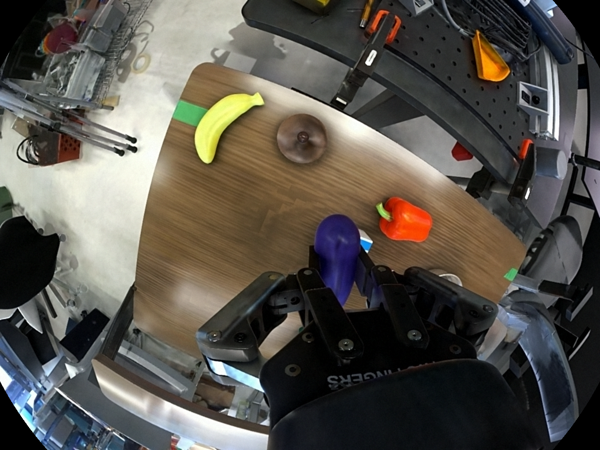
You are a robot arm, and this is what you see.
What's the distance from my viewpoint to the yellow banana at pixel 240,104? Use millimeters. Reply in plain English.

The yellow banana at pixel 240,104 lies at roughly 215 millimeters from the camera.

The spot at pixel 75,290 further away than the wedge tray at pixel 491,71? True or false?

True.

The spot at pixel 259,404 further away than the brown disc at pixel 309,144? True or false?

True.

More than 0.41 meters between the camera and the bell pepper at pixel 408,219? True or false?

False.

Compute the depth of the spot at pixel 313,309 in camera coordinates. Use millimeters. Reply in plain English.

The distance between the lens and the spot at pixel 313,309 is 89 millimeters.

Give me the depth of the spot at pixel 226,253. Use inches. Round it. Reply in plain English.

The distance from the camera to the spot at pixel 226,253 is 11 inches.

